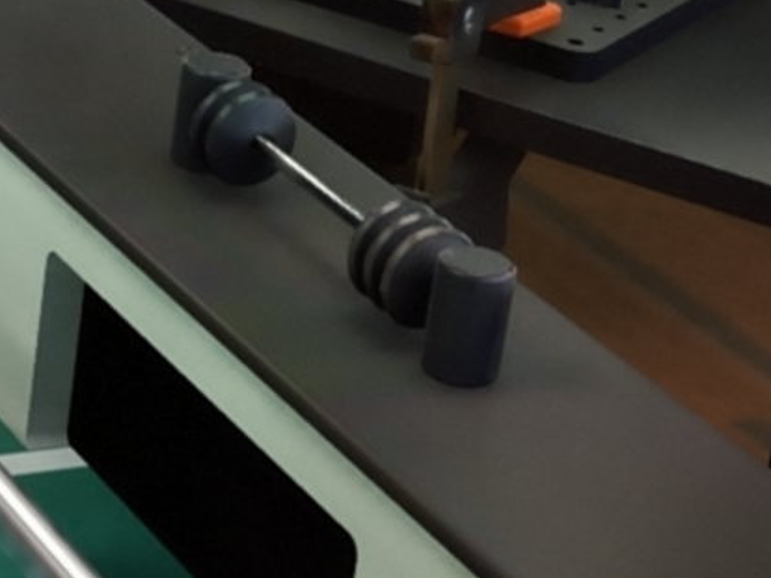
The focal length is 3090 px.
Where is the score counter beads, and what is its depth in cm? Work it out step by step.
Location: (231, 133)
Edge pixels: (212, 173), (272, 93)
Span in pixels = √((272 - 212)² + (173 - 93)²) = 100 px
Physical span ≈ 3.3 cm
Distance from the camera = focal length × physical span / span in pixels = 3090 × 3.3 / 100 = 102.0 cm
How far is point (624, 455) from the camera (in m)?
0.88
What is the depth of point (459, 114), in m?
1.37
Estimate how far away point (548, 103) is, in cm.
136.5
